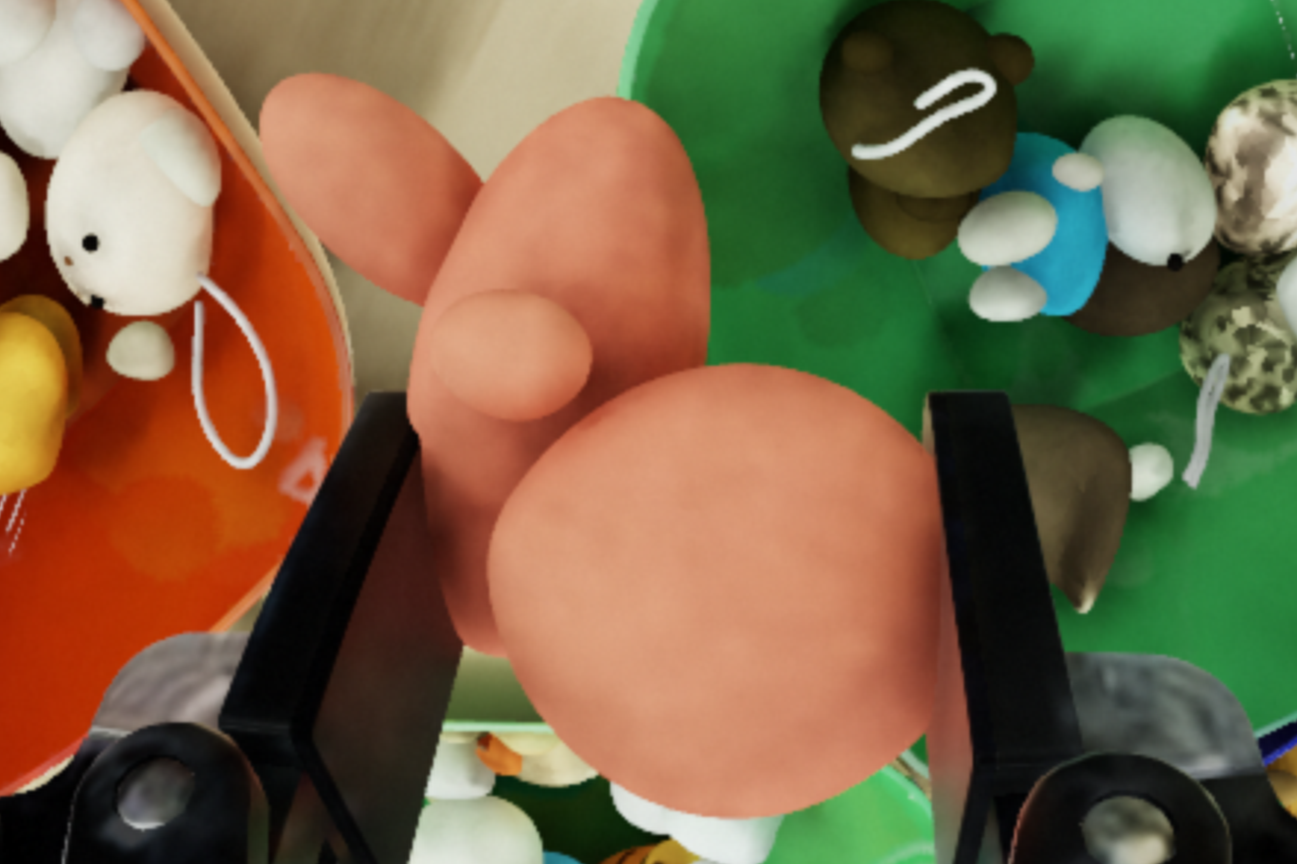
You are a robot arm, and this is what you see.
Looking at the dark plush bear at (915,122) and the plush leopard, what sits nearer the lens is the dark plush bear.
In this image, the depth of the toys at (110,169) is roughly 19 cm.
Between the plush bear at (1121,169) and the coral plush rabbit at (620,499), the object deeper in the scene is the plush bear.
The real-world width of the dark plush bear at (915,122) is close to 4 cm.
